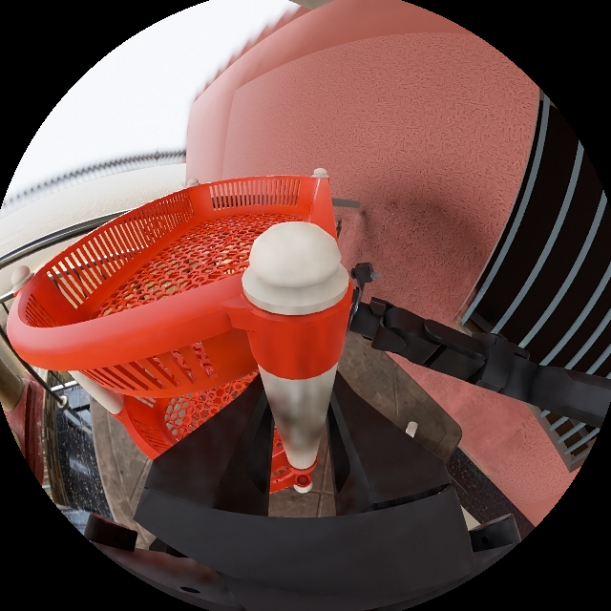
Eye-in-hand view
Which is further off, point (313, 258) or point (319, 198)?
Point (319, 198)
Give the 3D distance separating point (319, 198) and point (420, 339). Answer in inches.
11.4 inches
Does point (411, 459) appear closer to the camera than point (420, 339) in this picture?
Yes
